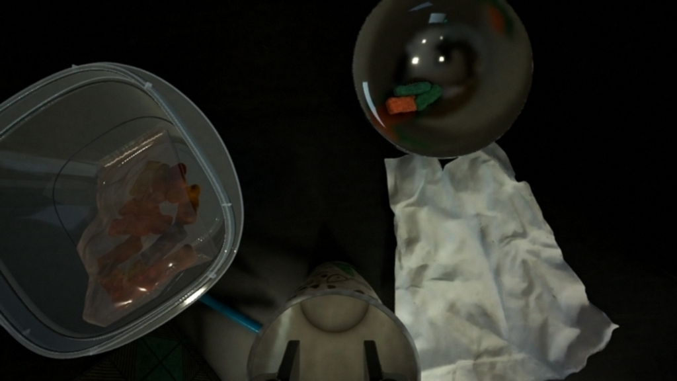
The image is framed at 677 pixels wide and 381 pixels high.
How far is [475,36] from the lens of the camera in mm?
229

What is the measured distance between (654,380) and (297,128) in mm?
394

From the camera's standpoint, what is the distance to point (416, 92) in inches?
9.78

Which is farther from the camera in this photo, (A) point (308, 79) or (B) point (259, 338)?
(A) point (308, 79)

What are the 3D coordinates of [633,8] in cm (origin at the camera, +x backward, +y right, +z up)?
(-25.8, 25.8, 15.9)

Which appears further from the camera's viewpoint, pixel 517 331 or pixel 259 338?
pixel 517 331

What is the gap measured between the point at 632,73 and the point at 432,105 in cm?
17.8

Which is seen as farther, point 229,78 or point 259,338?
point 229,78

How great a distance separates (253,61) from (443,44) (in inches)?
6.38

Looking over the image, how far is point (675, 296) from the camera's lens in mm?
264

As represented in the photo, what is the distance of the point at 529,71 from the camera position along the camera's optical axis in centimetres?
20.1

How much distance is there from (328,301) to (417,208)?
11.0 cm

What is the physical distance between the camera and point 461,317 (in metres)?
0.251

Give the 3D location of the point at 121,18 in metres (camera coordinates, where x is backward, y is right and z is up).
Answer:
(-0.256, -0.189, 0.149)

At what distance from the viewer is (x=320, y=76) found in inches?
10.15

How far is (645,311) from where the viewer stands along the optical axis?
0.264 m

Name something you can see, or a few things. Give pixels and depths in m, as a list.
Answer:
- clear plastic package (126, 233): 0.188 m
- green gummy sweet (422, 99): 0.250 m
- blue pencil (254, 327): 0.256 m

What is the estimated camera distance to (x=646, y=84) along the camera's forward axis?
0.259 m
